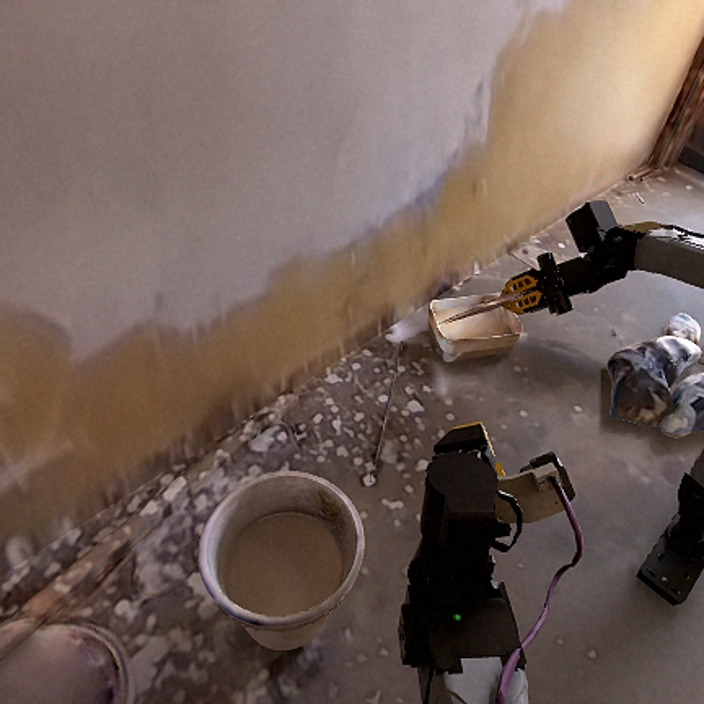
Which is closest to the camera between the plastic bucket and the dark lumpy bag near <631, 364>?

the plastic bucket

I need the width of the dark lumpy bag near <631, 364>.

roughly 13.0 centimetres

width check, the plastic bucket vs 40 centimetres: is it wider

nope

